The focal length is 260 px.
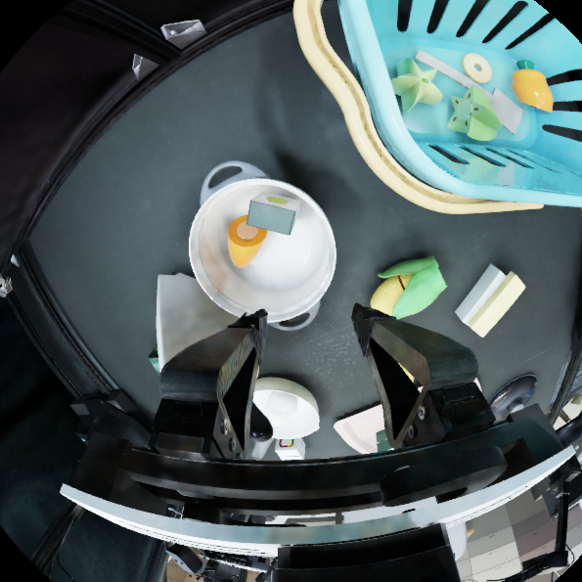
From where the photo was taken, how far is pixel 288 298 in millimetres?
236

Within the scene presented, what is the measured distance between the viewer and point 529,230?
0.198 metres

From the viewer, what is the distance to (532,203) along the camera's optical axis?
0.088 m

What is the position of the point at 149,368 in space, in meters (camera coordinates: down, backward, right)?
(0.120, -0.359, -0.226)

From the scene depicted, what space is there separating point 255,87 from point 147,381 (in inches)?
17.32

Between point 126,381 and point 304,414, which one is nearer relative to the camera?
point 304,414

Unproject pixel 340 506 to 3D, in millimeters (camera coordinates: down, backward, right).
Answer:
(67, -61, 15)

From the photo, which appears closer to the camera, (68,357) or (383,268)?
(383,268)

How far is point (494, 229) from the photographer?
207mm

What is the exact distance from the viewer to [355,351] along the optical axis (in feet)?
0.965

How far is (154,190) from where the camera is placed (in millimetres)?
235

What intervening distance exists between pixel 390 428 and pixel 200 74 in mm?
307

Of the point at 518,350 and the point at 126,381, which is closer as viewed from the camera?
the point at 518,350

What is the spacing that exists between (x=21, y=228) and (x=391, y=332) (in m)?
0.522

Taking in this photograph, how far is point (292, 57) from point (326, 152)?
0.099 meters

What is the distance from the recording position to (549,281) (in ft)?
0.710

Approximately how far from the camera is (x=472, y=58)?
0.419 ft
